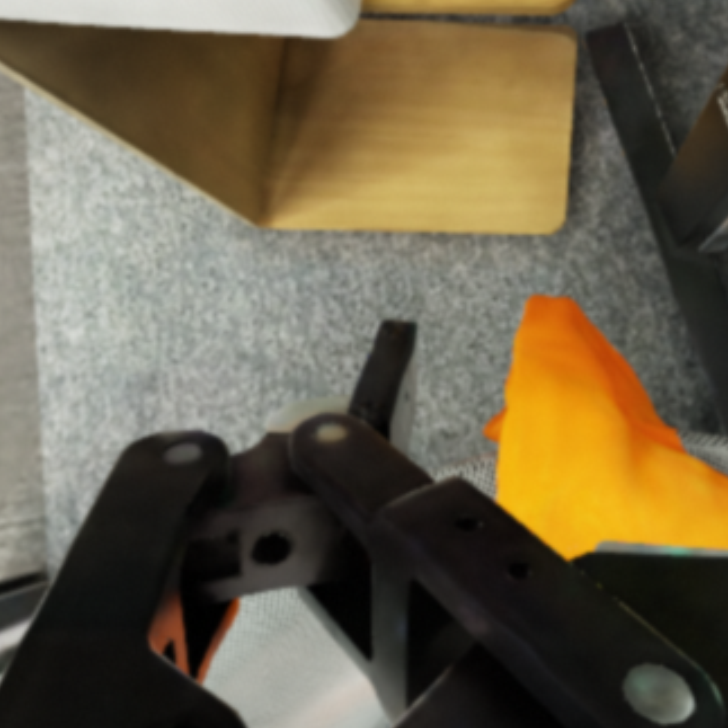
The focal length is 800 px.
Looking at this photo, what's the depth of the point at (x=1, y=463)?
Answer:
roughly 128.2 centimeters
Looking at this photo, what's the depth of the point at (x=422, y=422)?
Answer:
roughly 114.8 centimeters
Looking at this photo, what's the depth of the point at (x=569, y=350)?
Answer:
roughly 31.4 centimeters
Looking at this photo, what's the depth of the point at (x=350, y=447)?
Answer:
roughly 11.3 centimeters
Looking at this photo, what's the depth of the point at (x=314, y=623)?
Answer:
roughly 35.5 centimeters
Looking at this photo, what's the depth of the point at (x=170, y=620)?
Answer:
roughly 9.5 centimeters
